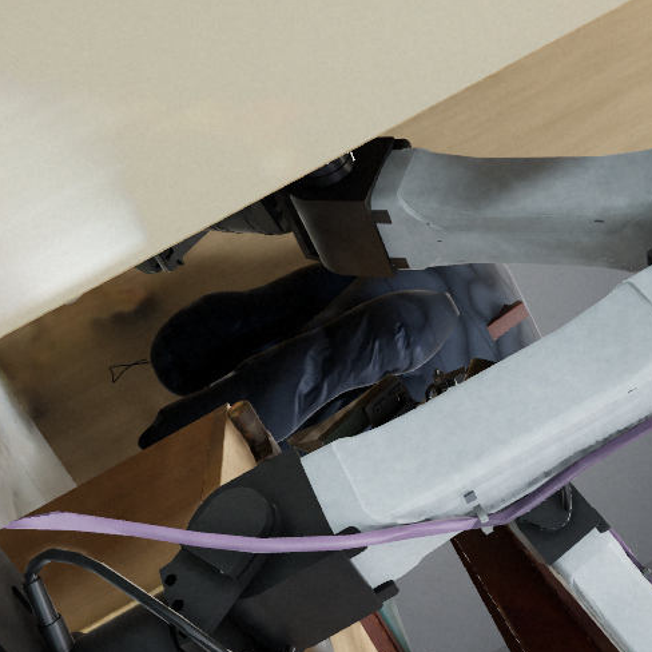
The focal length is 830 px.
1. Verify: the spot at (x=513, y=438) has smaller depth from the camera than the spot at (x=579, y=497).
Yes.
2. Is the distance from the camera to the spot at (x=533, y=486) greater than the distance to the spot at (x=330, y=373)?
No.
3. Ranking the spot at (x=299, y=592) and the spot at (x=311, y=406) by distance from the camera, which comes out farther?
spot at (x=311, y=406)
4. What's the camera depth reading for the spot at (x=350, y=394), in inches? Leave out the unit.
48.0
